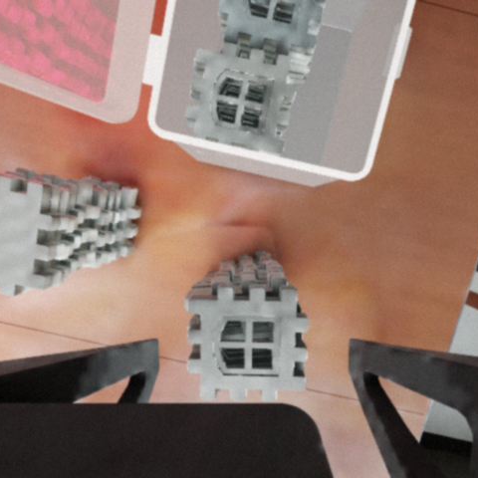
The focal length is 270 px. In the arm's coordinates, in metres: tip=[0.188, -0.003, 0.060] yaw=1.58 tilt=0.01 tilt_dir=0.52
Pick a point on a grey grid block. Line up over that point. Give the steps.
Grey grid block: at (283, 360)
Where the gripper would land: (253, 344)
Offset right in the picture ≈ 0.013 m
Offset up in the picture ≈ -0.007 m
Picture right, in the arm's axes = (cos(yaw), sin(yaw)) = (cos(1.58), sin(1.58)) = (-0.009, 1.000)
Picture up, in the arm's axes = (-sin(yaw), cos(yaw)) = (-1.000, -0.009)
Move = offset right · picture right + offset up · picture up = 0.013 · (-0.009, 1.000) + (-0.007) · (-1.000, -0.009) = (0.007, 0.013) m
Goal = tip + move = (0.188, -0.003) + (0.007, 0.013) = (0.195, 0.010) m
Length of the move = √(0.007² + 0.013²) = 0.015 m
Lined up to begin with (within 0.02 m)? 0.015 < 0.02, so yes
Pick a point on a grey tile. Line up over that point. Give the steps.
Grey tile: at (81, 220)
Where the gripper would land: (253, 344)
Offset right in the picture ≈ -0.093 m
Offset up in the picture ≈ 0.055 m
Picture right, in the arm's axes = (cos(yaw), sin(yaw)) = (cos(1.58), sin(1.58)) = (-0.009, 1.000)
Picture up, in the arm's axes = (-sin(yaw), cos(yaw)) = (-1.000, -0.009)
Move = offset right · picture right + offset up · picture up = -0.093 · (-0.009, 1.000) + 0.055 · (-1.000, -0.009) = (-0.054, -0.093) m
Goal = tip + move = (0.188, -0.003) + (-0.054, -0.093) = (0.134, -0.096) m
Length of the move = √((-0.054)² + (-0.093)²) = 0.108 m
Lined up to begin with (within 0.02 m)? 0.108 ≥ 0.02, so no
